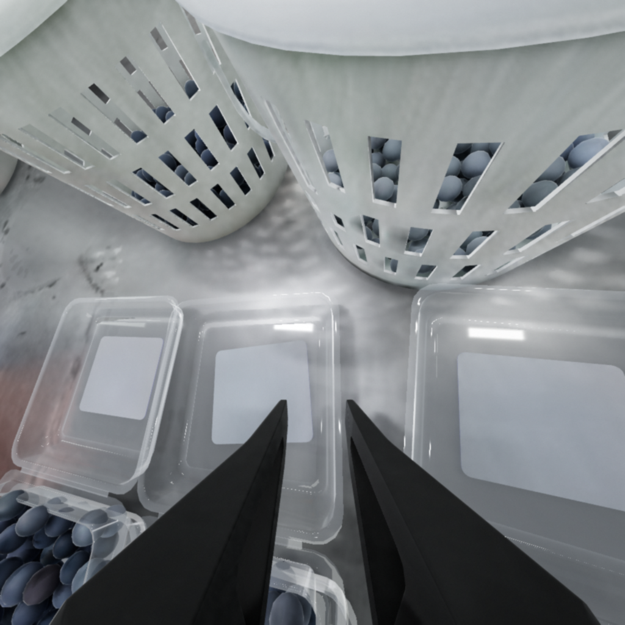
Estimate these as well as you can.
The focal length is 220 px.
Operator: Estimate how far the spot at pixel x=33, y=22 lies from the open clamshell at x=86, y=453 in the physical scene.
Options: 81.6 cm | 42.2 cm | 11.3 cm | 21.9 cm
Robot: 21.9 cm
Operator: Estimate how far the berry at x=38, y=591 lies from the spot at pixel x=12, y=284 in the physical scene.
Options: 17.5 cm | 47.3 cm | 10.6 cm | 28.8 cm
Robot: 28.8 cm
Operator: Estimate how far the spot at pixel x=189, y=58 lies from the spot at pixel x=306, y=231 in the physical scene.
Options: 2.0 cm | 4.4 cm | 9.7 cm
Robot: 9.7 cm
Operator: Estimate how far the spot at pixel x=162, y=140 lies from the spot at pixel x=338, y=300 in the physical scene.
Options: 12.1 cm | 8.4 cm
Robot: 12.1 cm
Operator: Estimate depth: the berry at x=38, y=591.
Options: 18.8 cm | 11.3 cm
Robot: 11.3 cm
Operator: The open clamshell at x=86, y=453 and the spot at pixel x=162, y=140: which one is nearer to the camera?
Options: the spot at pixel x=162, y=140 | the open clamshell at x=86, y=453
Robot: the spot at pixel x=162, y=140
